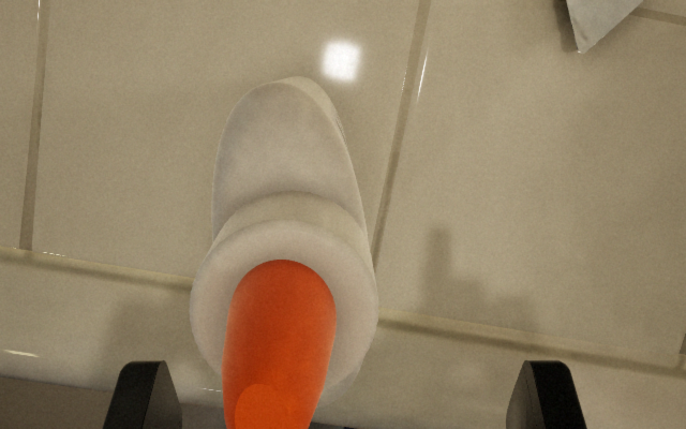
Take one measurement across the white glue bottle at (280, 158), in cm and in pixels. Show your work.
Physical size ≈ 2.2 cm
Opposite edges: (215, 158), (351, 160)
Size in pixels = √((351 - 215)² + (160 - 158)²) = 136 px
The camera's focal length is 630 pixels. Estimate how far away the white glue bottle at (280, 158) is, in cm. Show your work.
Distance = focal length · physical size / size in pixels = 630 · 2.2 / 136 = 10.2 cm
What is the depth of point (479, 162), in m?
0.200
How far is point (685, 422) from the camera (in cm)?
22.1
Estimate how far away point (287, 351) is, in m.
0.062
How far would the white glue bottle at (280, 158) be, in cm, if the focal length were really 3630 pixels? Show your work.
Distance = focal length · physical size / size in pixels = 3630 · 2.2 / 136 = 58.7 cm
